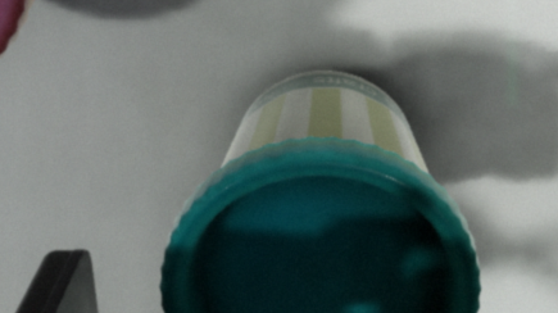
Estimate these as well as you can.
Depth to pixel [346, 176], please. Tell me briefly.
I'd estimate 14.4 cm.
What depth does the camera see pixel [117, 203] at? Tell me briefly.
About 21.2 cm.
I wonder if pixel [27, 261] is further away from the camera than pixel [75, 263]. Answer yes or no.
Yes
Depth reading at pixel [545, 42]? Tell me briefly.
Estimated at 19.2 cm.
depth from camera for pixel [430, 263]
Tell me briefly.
15.8 cm from the camera.
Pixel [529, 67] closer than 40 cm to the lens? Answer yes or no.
Yes
